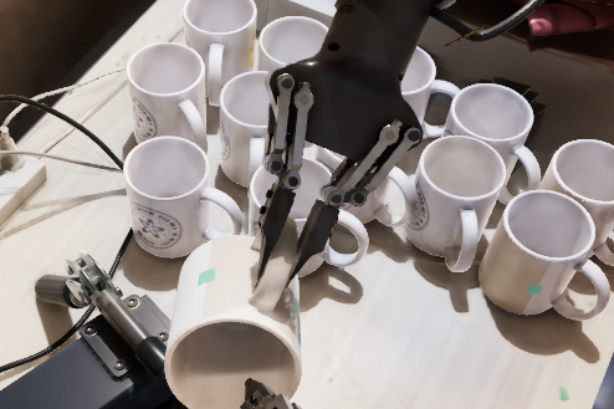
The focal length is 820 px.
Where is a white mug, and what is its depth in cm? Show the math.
Location: (546, 249)
Edges: (541, 311), (554, 191)
Size in pixels = √((554 - 541)² + (311 - 191)²) = 121 px
Actual size ≈ 12.0 cm
Depth = focal length × actual size / size in pixels = 820 × 12.0 / 121 = 81.3 cm
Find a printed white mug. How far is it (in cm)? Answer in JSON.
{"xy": [169, 190], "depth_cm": 89.5}
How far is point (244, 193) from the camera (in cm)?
91.5
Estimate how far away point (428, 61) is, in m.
0.894
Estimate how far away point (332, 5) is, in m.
0.991
